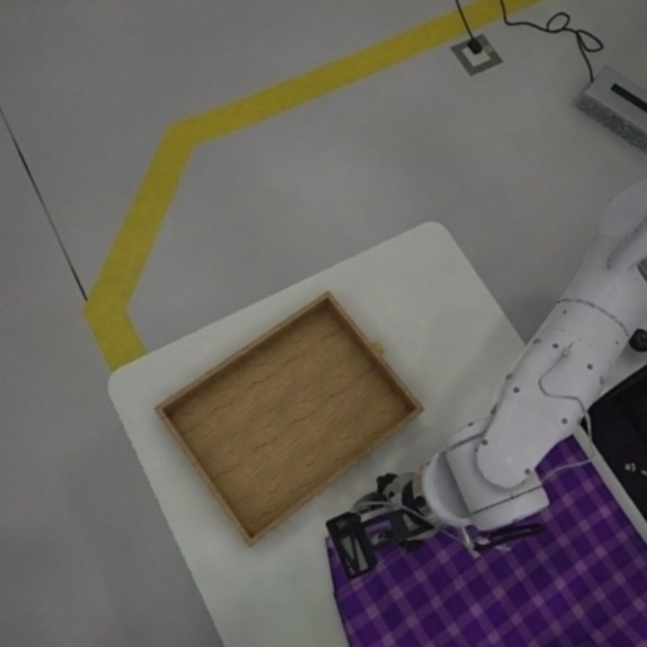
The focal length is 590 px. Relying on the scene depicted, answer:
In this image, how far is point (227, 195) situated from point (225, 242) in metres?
0.148

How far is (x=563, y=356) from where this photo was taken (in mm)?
579

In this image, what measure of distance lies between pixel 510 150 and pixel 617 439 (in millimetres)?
915

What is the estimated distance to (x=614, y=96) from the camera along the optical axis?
1767 millimetres

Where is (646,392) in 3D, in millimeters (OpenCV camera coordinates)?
(743, 160, 1353)

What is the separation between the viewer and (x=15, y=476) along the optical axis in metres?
1.427

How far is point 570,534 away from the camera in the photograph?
83.2 cm

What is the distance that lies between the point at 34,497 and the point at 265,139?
3.738 feet

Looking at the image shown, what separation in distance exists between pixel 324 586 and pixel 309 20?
1.717m

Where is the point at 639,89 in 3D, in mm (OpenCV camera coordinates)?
(951, -703, 1779)

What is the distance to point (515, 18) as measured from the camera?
1933 mm

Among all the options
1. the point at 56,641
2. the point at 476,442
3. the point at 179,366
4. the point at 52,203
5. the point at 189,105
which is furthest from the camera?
the point at 189,105

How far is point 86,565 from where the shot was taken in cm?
137.2

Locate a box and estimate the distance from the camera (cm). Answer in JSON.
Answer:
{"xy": [309, 373], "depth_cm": 88.4}

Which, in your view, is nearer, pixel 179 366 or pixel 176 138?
pixel 179 366

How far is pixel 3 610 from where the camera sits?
1.336 metres

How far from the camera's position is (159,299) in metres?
1.582
